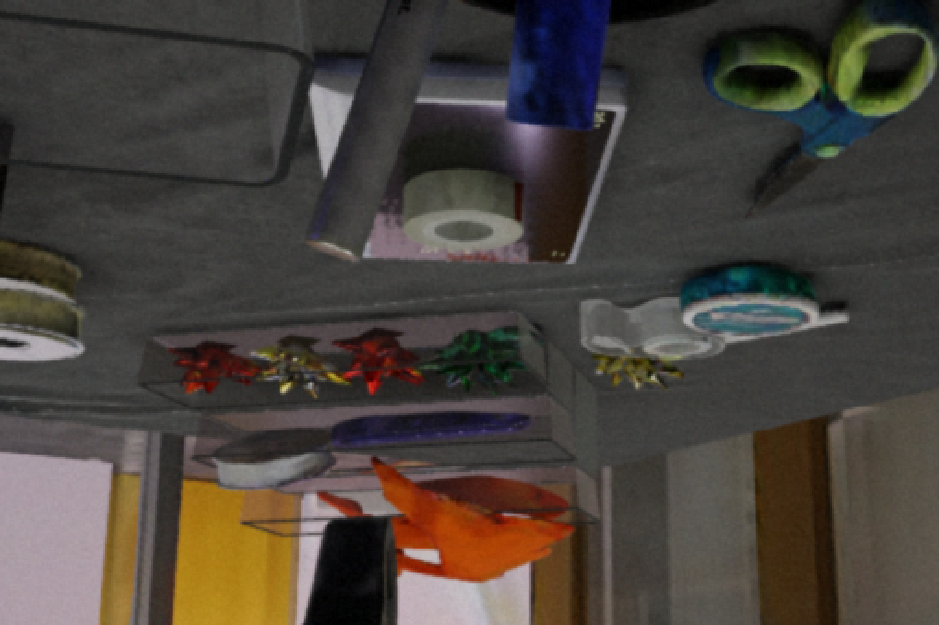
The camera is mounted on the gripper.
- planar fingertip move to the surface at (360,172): left by 47 millimetres, then up by 31 millimetres
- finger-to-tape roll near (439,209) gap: 437 millimetres
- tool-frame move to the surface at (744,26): right by 74 millimetres, then up by 35 millimetres, then forward by 364 millimetres
